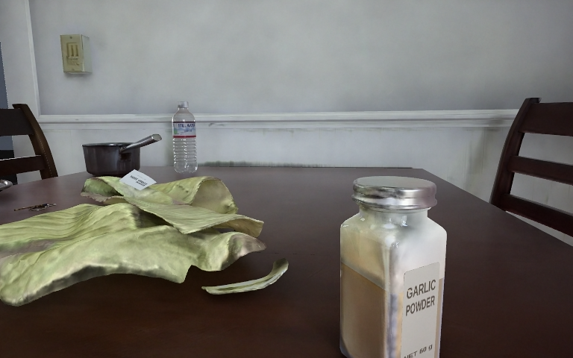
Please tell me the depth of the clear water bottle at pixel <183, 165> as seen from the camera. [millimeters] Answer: ~1001 millimetres
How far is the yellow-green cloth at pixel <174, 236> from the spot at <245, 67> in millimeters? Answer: ~925 millimetres
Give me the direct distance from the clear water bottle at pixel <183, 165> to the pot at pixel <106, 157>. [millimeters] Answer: ~191 millimetres
